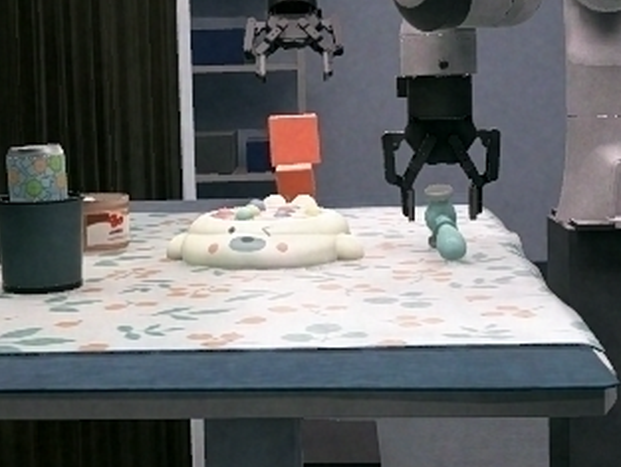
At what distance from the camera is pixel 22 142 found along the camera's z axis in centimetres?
202.3

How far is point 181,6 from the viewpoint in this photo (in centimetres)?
223.1

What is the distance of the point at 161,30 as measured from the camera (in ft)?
7.27

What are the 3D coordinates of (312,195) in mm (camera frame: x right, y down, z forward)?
(2, -50, 1577)

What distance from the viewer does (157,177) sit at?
88.09 inches

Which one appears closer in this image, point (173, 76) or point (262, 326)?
point (262, 326)

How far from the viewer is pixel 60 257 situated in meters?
1.18

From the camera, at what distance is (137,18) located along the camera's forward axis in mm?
2172

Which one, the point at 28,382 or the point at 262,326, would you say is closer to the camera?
the point at 28,382

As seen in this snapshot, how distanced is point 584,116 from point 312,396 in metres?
0.85

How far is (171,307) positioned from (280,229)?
243 mm

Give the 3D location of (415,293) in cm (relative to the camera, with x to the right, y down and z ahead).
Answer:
(10.0, 5.7, 114.3)

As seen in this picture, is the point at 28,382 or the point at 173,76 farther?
the point at 173,76

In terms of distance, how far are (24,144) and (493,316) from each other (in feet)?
3.98

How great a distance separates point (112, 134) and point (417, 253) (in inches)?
36.94

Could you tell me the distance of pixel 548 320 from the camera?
1005mm

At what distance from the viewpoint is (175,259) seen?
53.84 inches
